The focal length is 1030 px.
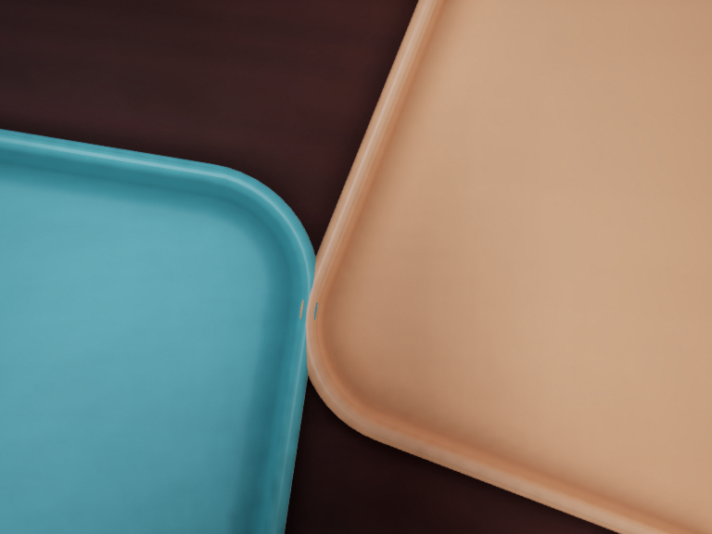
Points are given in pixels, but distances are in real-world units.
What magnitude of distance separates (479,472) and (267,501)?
0.05 meters

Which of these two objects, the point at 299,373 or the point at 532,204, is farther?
the point at 532,204

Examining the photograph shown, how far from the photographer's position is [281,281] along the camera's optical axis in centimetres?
24.3

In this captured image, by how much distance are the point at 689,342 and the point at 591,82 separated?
6.9 centimetres

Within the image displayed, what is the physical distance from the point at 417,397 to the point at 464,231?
42mm

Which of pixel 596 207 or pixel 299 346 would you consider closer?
pixel 299 346

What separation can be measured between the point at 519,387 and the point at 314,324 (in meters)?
0.06

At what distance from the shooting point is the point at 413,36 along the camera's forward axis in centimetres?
23.7

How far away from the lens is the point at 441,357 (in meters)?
0.25

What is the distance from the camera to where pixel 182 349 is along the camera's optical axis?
24.1 cm

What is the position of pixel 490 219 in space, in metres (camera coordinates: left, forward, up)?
(-0.033, 0.251, 0.012)

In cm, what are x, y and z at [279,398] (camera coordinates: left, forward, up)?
(1.7, 23.6, -3.0)

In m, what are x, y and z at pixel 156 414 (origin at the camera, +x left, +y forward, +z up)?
(0.046, 0.240, -0.034)

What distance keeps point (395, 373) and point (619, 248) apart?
64mm

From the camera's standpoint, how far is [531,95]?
0.831 ft

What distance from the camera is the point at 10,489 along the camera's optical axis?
0.773 ft

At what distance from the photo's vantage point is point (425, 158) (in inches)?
9.82

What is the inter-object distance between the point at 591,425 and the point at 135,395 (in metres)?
0.11

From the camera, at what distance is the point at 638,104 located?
256 millimetres

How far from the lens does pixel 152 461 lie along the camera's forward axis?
23.9 centimetres

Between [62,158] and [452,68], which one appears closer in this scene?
[62,158]
